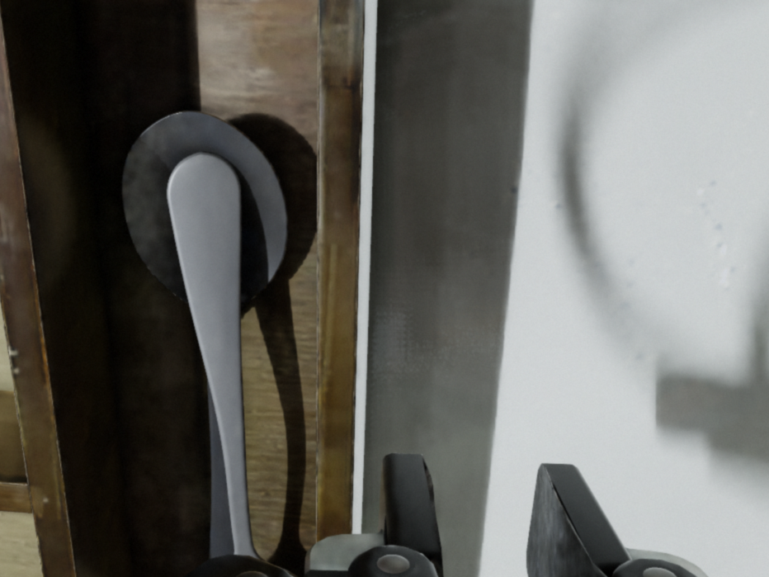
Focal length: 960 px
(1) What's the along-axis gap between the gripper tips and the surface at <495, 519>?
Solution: Roughly 4 inches.
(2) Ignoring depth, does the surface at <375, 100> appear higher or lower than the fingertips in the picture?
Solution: The surface at <375, 100> is higher in the picture.
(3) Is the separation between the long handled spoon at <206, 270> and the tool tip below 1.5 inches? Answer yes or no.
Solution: no
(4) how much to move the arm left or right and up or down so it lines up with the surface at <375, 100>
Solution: About 1 inch to the left and 3 inches up.
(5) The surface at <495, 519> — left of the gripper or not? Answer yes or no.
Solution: no
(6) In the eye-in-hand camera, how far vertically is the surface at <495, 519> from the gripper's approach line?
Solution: Target offset 2 inches down.
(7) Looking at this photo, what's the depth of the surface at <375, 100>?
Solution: Maybe 9 inches.
